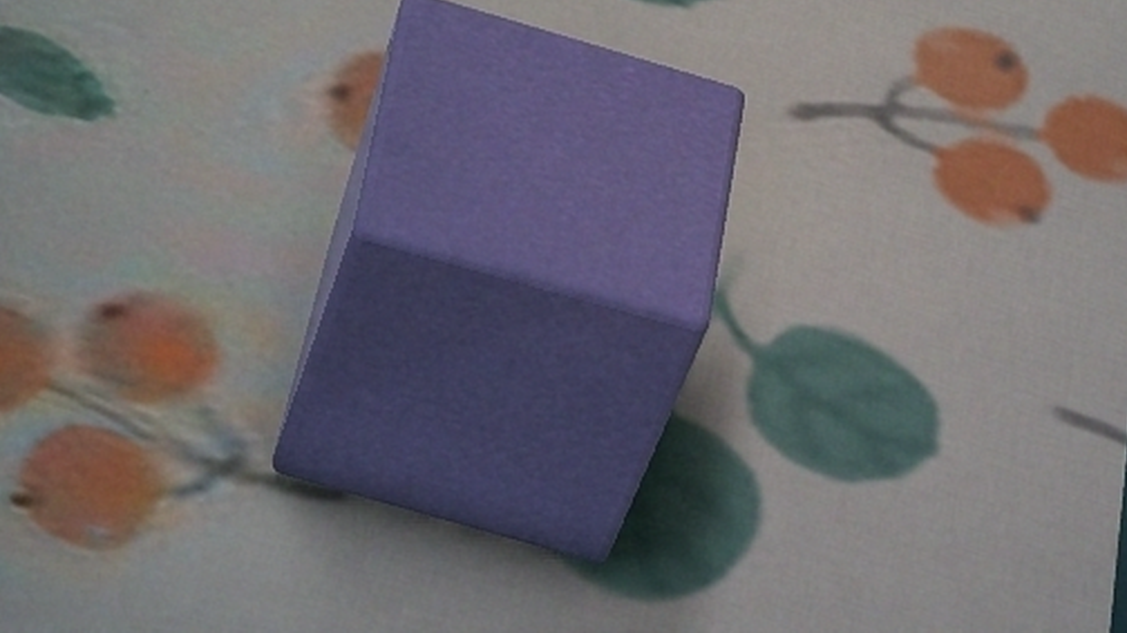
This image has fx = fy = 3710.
Before I do anything, I need to know how wide the purple cube is. Report lengths in centimetres. Reply in plain English. Roughly 5.6 centimetres.
